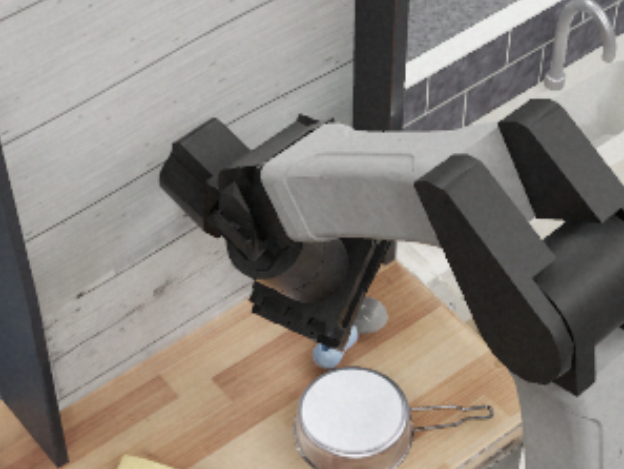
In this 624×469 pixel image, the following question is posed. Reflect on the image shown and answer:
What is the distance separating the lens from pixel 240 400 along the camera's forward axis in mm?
1241

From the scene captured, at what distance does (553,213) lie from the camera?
0.82 meters

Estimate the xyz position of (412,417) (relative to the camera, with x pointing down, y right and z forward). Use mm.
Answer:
(148, 82, 1229)

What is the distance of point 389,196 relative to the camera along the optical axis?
2.809 feet

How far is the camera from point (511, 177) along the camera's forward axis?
0.82 meters

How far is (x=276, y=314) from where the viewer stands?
1140 millimetres

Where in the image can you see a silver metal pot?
[345, 413]

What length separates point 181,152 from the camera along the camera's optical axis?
3.451 ft

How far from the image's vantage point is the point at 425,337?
128.2 cm

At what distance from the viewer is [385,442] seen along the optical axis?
1.18m
